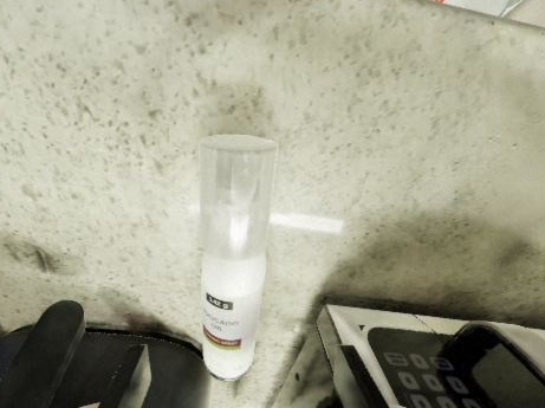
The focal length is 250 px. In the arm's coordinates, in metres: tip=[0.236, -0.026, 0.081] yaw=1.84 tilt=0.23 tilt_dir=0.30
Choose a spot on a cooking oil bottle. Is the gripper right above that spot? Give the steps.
Cooking oil bottle: at (235, 273)
Where the gripper would land: (239, 270)
Gap right in the picture ≈ -0.003 m
Gap up in the picture ≈ -0.002 m
Picture right, in the arm's axes = (cos(yaw), sin(yaw)) = (cos(1.84), sin(1.84)) = (-0.266, 0.964)
Picture up, in the arm's axes = (-sin(yaw), cos(yaw)) = (-0.964, -0.266)
Move = gap right × picture right + gap up × picture up = -0.003 × (-0.266, 0.964) + (-0.002) × (-0.964, -0.266) = (0.003, -0.002) m
Target = tip + move = (0.236, -0.026) + (0.003, -0.002) = (0.239, -0.028) m
Distance to move = √(0.003² + (-0.002)²) = 0.004 m
Lined up (within 0.02 m)? 0.004 < 0.02, so yes
